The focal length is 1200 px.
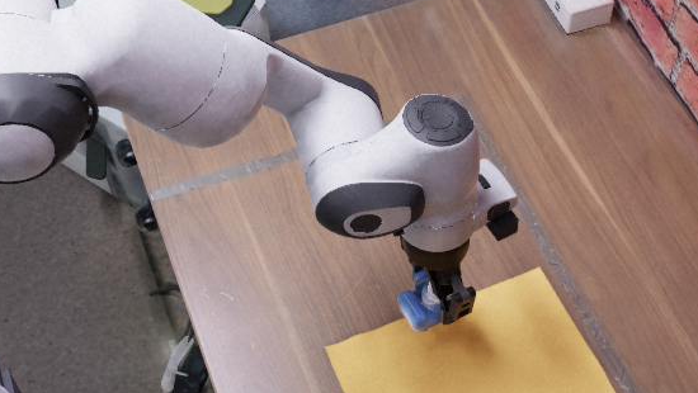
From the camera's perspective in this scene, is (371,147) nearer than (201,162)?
Yes

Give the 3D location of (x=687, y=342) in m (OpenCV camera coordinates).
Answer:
(0.416, 0.180, 1.486)

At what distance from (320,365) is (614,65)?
2.117 ft

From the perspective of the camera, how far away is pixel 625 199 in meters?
1.619

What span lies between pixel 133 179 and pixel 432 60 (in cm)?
102.2

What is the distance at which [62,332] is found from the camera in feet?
8.329

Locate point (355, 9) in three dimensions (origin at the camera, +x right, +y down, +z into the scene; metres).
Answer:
(0.018, -0.478, 3.077)

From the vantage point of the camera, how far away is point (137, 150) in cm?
170.4

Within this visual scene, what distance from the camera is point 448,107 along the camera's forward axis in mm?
1193

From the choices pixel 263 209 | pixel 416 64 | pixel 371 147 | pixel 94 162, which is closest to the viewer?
pixel 371 147

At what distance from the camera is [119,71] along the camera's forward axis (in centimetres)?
96.9

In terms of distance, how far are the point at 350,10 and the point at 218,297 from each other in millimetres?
1648

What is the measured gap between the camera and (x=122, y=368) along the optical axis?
248.2 centimetres

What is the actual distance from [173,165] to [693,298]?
2.364ft

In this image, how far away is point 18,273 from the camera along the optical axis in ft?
8.641

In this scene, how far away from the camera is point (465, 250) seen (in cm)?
133.6

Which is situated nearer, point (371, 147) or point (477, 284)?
point (371, 147)

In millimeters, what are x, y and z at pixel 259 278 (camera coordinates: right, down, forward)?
(-117, 107, 1567)

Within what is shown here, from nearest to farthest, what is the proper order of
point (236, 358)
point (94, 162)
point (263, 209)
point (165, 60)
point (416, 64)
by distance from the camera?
1. point (165, 60)
2. point (236, 358)
3. point (263, 209)
4. point (416, 64)
5. point (94, 162)

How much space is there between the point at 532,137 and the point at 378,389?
0.449 metres

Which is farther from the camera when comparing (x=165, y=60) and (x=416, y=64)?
(x=416, y=64)

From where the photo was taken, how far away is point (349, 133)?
3.986 ft

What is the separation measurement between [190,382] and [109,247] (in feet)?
1.359
